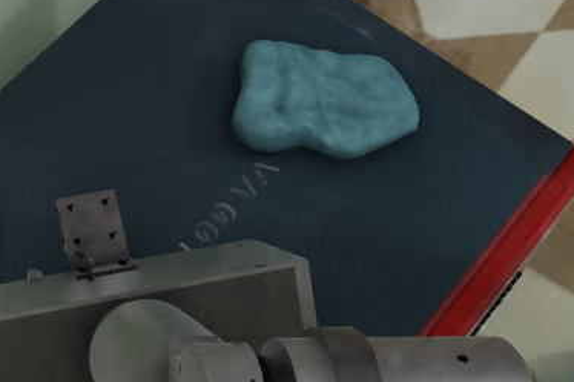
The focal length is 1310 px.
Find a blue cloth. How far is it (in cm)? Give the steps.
Position in the image: (278, 105)
Edge pixels: (239, 93), (418, 121)
Apparent span = sqrt((418 - 239)**2 + (121 - 93)**2) = 181 px
Actual span ~ 11.0 cm
Depth = focal length * actual span / apparent span = 1310 * 11.0 / 181 = 79.6 cm
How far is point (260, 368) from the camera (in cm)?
36.6
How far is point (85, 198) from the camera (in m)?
0.588
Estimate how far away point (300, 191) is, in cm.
74.9
